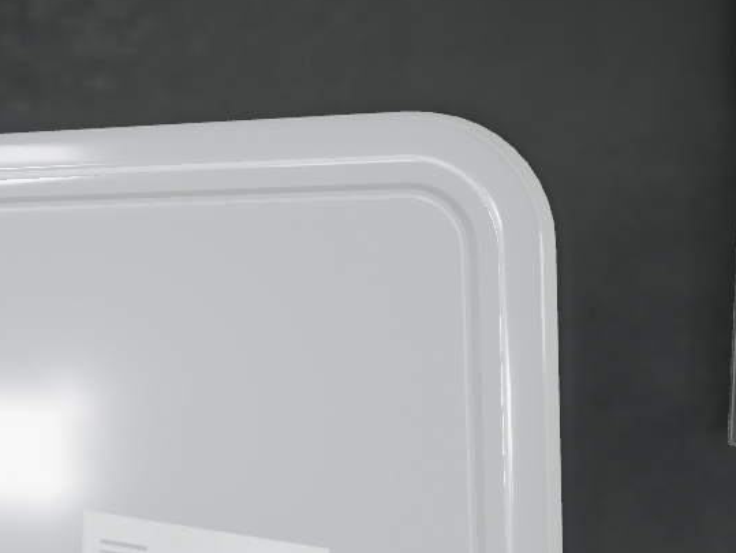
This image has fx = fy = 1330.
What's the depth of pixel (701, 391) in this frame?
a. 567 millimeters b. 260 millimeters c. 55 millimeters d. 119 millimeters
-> b.
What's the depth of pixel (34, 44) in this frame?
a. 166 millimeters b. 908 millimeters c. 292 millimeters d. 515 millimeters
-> c.
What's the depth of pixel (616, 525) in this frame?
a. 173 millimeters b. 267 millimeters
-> b.
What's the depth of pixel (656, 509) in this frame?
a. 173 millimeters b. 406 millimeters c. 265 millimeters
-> c.
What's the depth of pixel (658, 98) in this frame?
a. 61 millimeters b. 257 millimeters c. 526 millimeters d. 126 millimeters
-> b.
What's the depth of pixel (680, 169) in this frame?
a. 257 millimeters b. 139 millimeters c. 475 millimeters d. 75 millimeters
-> a.
